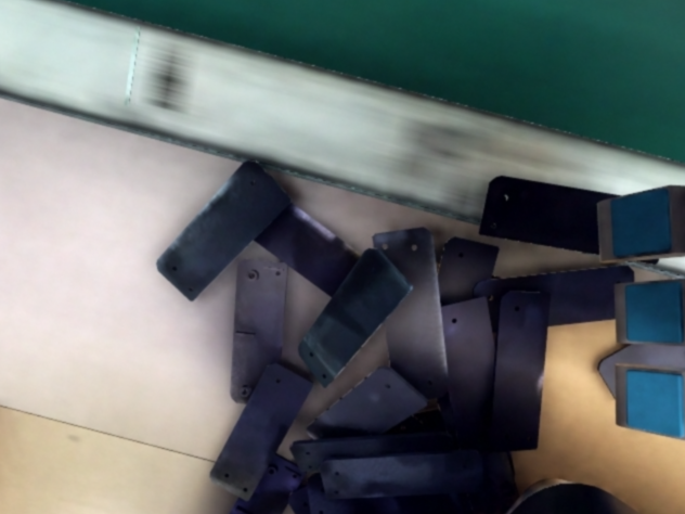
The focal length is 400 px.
Query: Estimate the distance between the camera and the grey cover plate at pixel 384,407.
Result: 7.3 inches
Query: Depth difference? the point at 376,344 vs. the dark cover plate at pixel 564,219.
Result: 1.6 inches
Query: depth of the point at 670,166
Result: 6.9 inches
Query: Looking at this photo, what's the depth of the point at 121,54?
Result: 8.3 inches
Query: What distance separates the point at 183,285 from the camera?
Result: 8.9 inches
Query: Depth-wise, the point at 185,41 or the point at 68,226: which comes first?
Result: The point at 185,41
Query: How far is the point at 437,411 from me, looking through this camera?
Result: 8.4 inches
Query: I need the actual distance from the grey cover plate at pixel 384,407 to the dark cover plate at pixel 564,219, not the on-screen one.
Result: 4.8 inches
